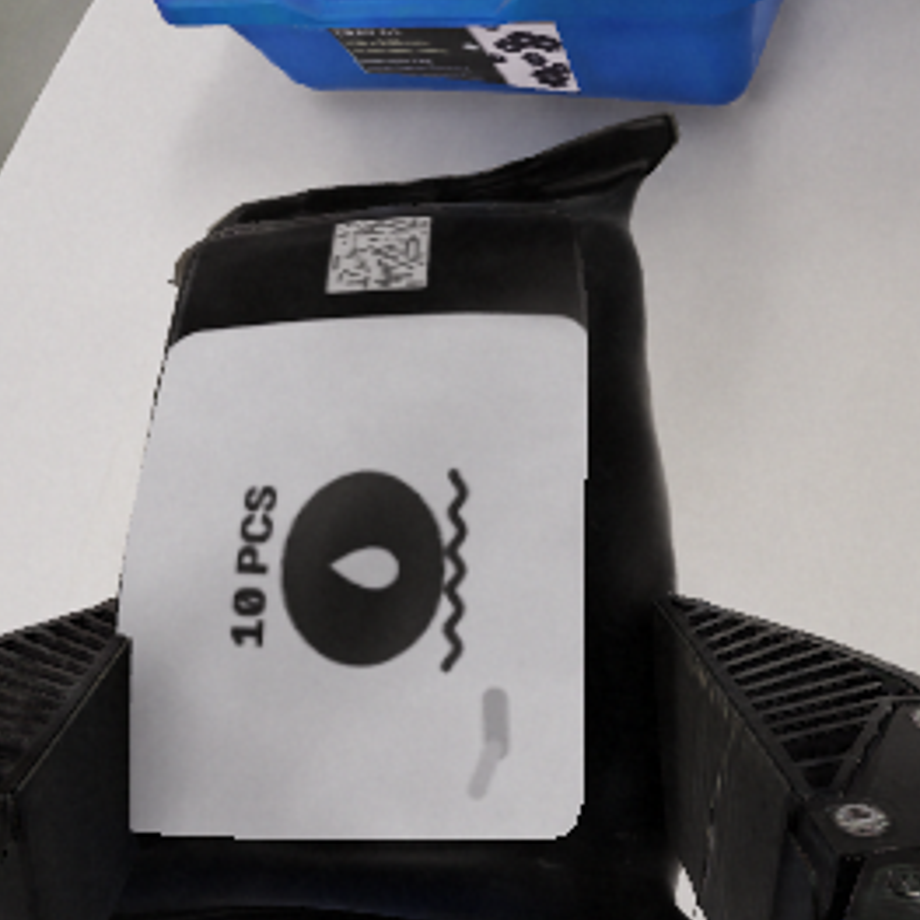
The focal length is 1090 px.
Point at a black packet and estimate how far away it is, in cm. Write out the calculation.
Pixel: (358, 400)
Edge pixels: (126, 538), (677, 569)
Span in pixels = sqrt((677 - 126)^2 + (569 - 538)^2) = 552 px
True span ≈ 7.1 cm
Distance = focal length * true span / span in pixels = 1090 * 7.1 / 552 = 14.0 cm
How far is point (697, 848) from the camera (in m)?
0.12
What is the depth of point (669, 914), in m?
0.12
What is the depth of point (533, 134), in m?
0.37
